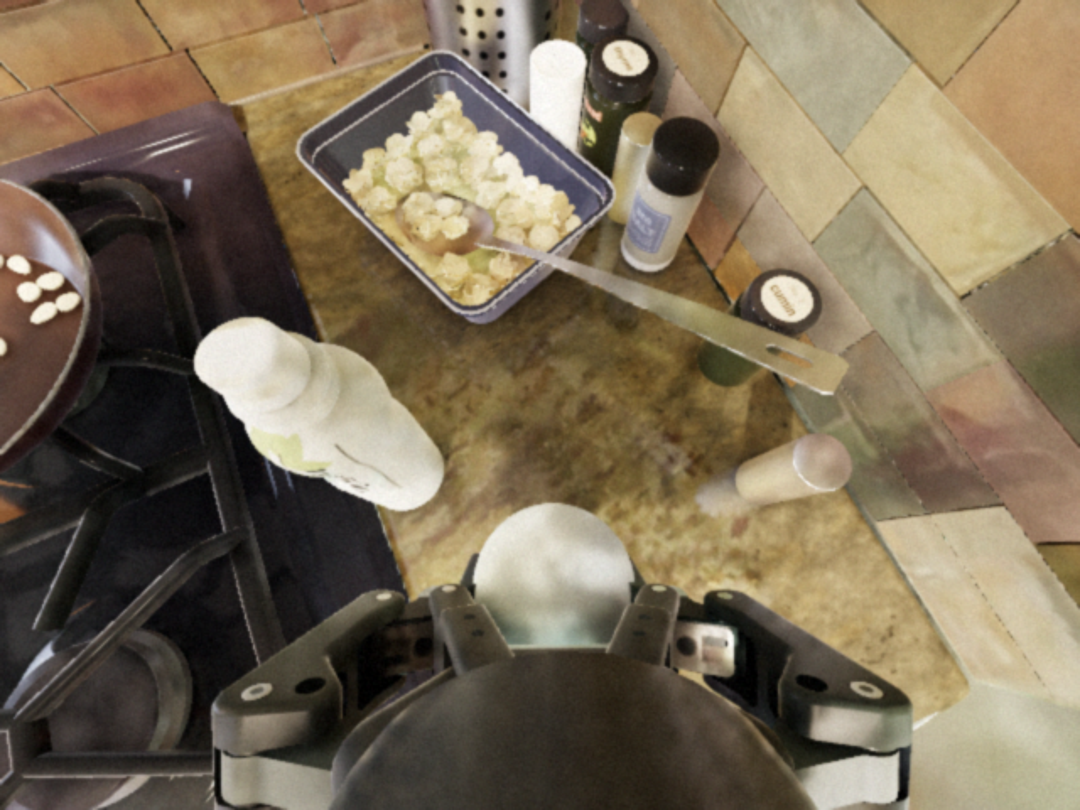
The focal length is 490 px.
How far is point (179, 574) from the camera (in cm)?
25.6
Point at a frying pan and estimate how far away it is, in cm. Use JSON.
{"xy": [39, 388], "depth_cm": 28.0}
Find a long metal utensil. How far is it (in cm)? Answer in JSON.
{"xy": [739, 331], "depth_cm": 25.2}
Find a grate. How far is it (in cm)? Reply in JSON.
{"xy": [24, 738], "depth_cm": 23.2}
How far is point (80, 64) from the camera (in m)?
0.361
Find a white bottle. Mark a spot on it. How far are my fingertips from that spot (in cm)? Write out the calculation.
Where the fingertips would meet: at (550, 576), depth ≈ 19.9 cm
White bottle: at (355, 442), depth ≈ 18.2 cm
Forward = object depth − fingertip depth = 18.2 − 19.9 = -1.7 cm
Right of the fingertips ≈ -7.2 cm
Down from the fingertips ≈ -5.5 cm
Total distance = √(forward² + right² + down²) = √((-1.7)² + (-7.2)² + (-5.5)²) = 9.2 cm
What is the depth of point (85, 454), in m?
0.273
